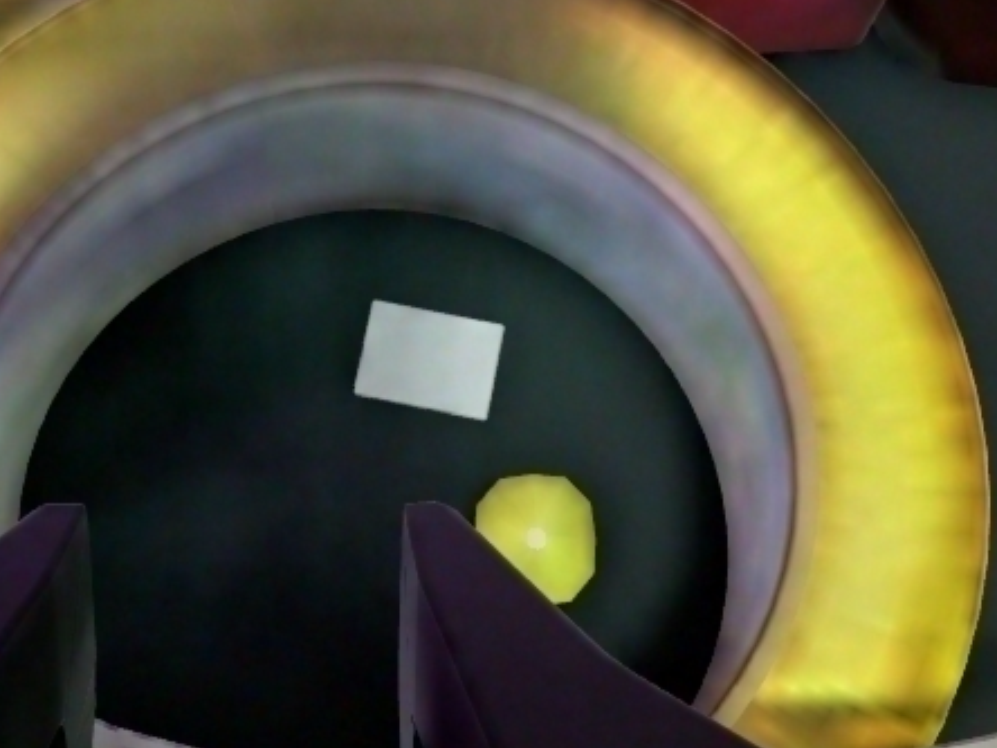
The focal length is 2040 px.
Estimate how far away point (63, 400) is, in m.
0.228
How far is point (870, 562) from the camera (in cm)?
18.0
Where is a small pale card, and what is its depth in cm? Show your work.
Pixel: (414, 351)
Endpoints: (361, 346), (496, 373)
Size in pixels = sqrt((496 - 361)^2 + (373 - 346)^2) = 138 px
True size: about 1.5 cm
Depth = focal length * true size / size in pixels = 2040 * 1.5 / 138 = 22.2 cm
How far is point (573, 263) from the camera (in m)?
0.227
